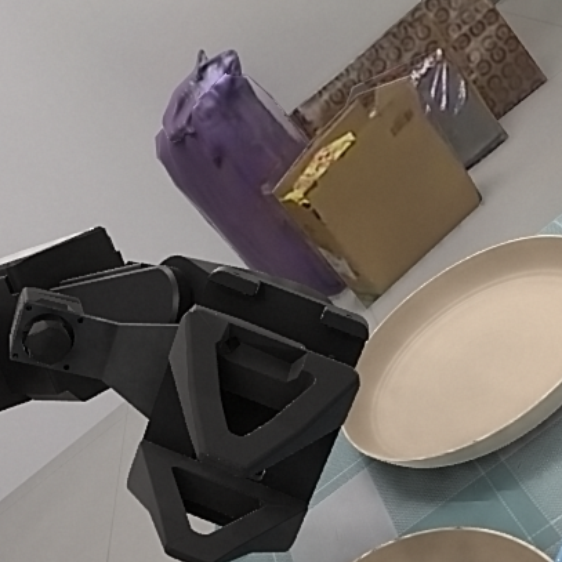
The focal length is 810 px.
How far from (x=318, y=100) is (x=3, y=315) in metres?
1.582

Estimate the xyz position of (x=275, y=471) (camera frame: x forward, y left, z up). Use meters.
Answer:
(0.301, 0.002, -0.072)

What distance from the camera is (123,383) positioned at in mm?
330

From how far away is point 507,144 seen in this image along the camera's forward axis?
1.898 meters

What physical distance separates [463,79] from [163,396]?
68.37 inches

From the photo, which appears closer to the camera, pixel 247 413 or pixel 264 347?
pixel 264 347

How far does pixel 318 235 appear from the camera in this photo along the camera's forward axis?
66.93 inches

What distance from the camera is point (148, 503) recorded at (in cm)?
26.3

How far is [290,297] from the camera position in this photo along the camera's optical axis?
1.026ft

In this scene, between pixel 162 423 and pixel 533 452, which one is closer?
pixel 162 423

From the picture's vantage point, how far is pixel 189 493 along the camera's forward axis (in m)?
0.290

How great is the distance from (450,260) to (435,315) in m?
1.057

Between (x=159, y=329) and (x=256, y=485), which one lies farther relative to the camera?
(x=159, y=329)

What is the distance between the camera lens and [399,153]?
1709 millimetres

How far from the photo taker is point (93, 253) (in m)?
0.552

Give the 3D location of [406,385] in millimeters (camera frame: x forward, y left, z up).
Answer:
(600, -91, -77)

